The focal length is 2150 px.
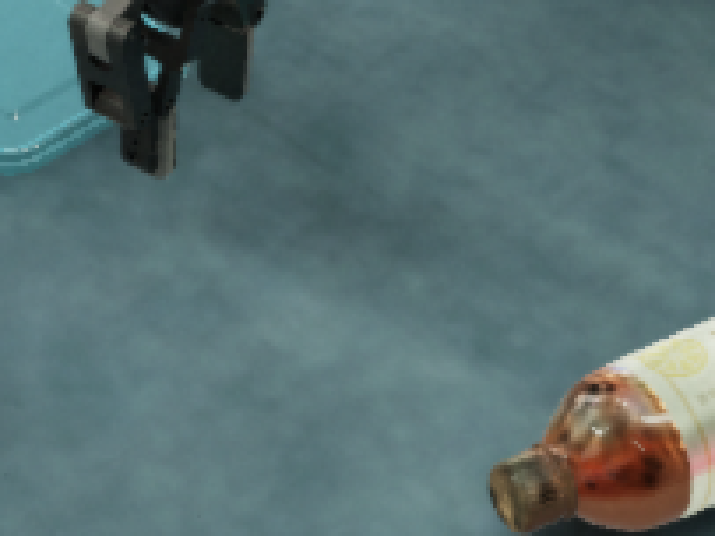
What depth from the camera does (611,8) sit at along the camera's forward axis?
3.386 ft

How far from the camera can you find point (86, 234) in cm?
90.2

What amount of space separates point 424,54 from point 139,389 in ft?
0.788

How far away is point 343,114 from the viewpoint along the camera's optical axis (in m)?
0.965

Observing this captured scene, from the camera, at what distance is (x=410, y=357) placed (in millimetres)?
872

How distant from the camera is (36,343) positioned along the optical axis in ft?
2.819

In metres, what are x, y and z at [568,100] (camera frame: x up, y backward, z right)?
(0.077, -0.985, 0.097)

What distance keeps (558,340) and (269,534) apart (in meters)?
0.157

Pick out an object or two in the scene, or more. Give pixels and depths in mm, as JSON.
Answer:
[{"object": "lid", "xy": [12, 114], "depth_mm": 936}]

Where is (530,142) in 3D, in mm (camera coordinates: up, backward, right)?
(56, -964, 77)

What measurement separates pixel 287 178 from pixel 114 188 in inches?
2.95

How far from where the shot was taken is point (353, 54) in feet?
3.259

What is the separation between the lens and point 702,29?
102.8 centimetres

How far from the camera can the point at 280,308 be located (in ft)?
2.899
